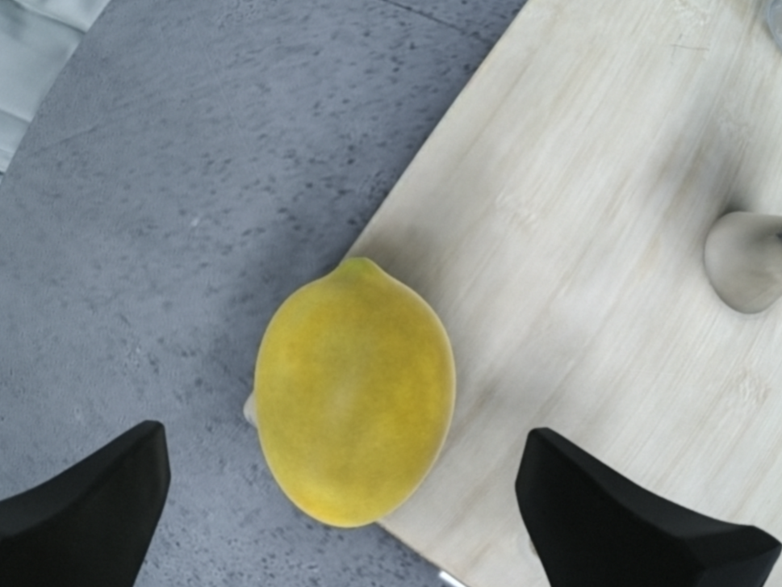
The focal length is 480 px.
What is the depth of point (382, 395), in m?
0.125
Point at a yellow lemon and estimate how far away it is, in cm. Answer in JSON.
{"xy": [389, 379], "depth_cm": 12.5}
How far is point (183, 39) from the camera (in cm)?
24.3
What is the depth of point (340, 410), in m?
0.124
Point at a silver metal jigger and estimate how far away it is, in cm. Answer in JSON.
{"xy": [754, 279], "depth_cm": 12.7}
